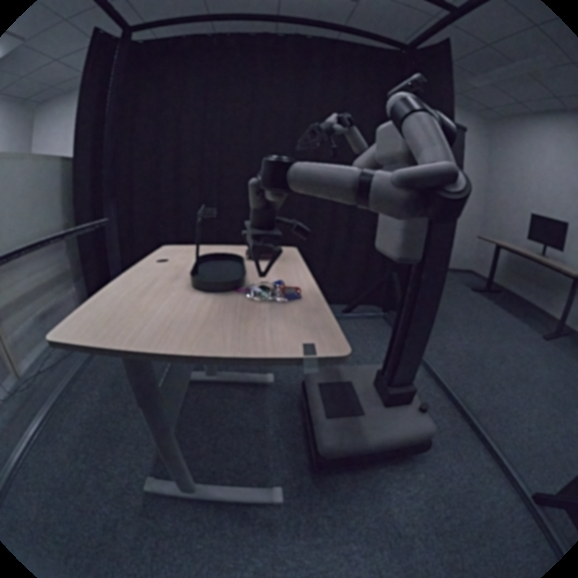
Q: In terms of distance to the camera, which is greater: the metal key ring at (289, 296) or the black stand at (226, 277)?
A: The black stand is further.
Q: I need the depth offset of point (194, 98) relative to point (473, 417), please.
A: Point (194, 98) is 0.62 m farther back.
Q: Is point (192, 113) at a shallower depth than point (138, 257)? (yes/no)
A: yes
